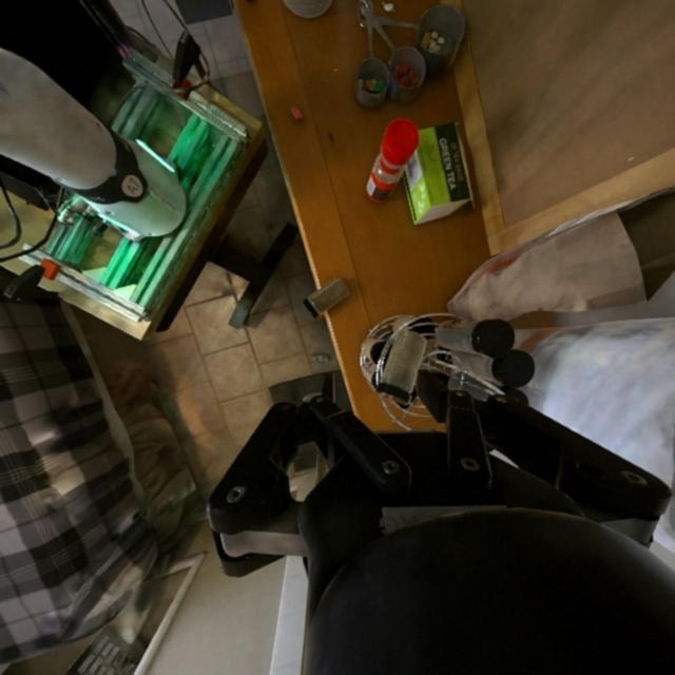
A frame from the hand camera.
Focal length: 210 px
Which is the more faraway one, the measuring cups at (x=450, y=27) or the paper bag at (x=618, y=275)? Reply in plain English.
Answer:
Depth comparison of the measuring cups at (x=450, y=27) and the paper bag at (x=618, y=275): the farther is the measuring cups.
In this image, which is closer: the spice jar at (x=399, y=358) or the wire spice rack at (x=386, y=335)? Reply in plain English.
Answer:
Looking at the spice jar at (x=399, y=358) and the wire spice rack at (x=386, y=335), what sits nearer the lens is the spice jar.
how about the spot at pixel (x=447, y=227), is it farther than 70 cm from the camera
Reply YES or NO.
Answer:
NO
